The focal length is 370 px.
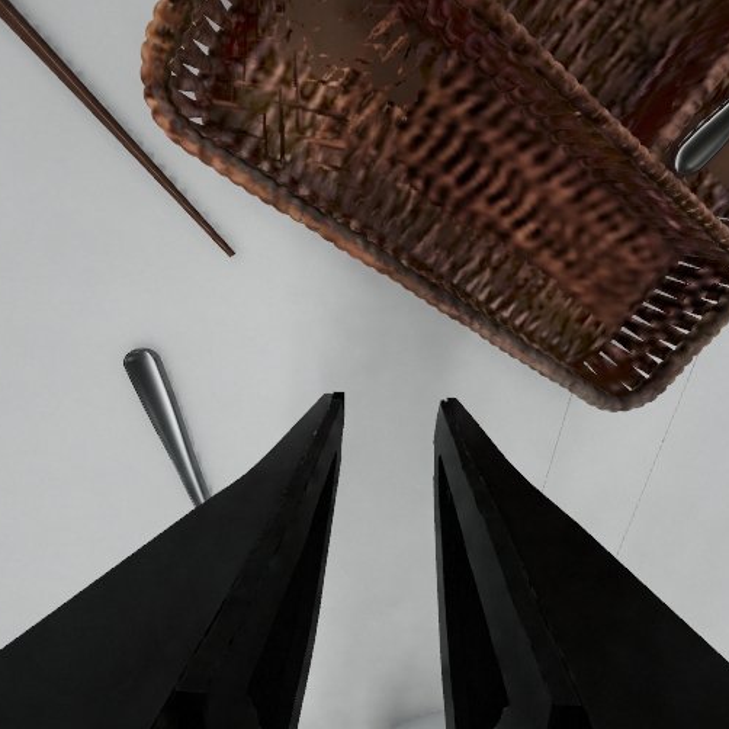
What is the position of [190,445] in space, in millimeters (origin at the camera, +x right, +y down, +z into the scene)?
(-92, 34, 227)

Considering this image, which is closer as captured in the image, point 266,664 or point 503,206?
point 266,664

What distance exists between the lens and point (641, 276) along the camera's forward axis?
17.7 centimetres

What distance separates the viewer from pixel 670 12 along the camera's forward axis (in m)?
0.117

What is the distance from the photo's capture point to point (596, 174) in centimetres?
14.6

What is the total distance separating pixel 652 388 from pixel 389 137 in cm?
16.3

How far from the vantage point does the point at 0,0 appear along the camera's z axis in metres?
0.122

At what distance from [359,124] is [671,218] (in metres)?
0.145

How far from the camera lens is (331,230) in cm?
12.3

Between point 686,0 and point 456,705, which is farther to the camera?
point 686,0

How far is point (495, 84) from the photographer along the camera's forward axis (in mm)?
128

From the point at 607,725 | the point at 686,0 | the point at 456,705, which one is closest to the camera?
the point at 607,725

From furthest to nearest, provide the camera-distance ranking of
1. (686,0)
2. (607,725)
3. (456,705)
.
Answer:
1. (686,0)
2. (456,705)
3. (607,725)

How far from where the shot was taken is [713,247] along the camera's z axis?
13.9 centimetres

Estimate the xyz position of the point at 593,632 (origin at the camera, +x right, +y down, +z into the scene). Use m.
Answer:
(0.023, 0.024, 0.040)

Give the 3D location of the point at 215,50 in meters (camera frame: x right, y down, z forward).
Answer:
(-0.056, -0.125, 0.125)

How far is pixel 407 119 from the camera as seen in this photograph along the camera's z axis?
140mm

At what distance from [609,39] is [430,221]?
0.358 feet

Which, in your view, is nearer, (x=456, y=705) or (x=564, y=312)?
(x=456, y=705)

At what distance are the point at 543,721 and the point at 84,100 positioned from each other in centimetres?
21.3

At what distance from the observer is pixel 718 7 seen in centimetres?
10.7

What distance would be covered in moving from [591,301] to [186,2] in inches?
8.27
